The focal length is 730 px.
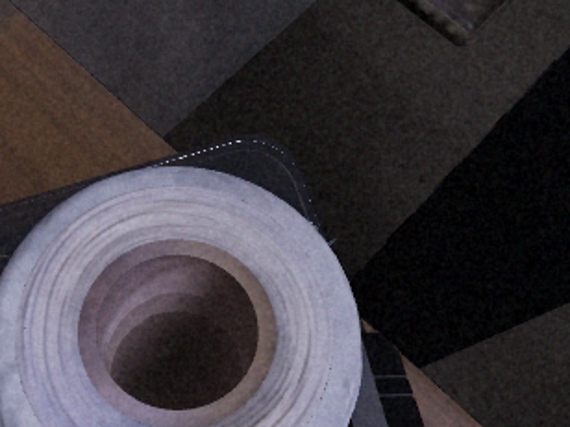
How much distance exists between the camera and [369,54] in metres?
1.398

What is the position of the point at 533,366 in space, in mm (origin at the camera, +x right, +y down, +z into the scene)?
(397, 250, 1237)

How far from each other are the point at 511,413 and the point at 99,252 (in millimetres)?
1216

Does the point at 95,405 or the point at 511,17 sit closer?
the point at 95,405

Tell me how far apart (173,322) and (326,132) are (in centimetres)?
122.6

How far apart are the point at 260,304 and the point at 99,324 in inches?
0.80

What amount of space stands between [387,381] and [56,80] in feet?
0.835

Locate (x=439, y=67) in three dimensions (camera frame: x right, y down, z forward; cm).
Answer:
(27.5, -26.3, 141.1)

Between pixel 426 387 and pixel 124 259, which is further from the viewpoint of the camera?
pixel 426 387

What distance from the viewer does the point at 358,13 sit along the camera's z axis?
1426 mm

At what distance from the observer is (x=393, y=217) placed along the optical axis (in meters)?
1.291

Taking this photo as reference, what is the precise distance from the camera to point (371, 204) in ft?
4.243

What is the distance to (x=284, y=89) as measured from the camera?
134.6 cm

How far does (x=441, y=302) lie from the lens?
78.7cm

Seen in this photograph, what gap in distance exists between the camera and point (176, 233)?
3.70 inches

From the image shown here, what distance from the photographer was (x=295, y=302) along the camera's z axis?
0.301 feet
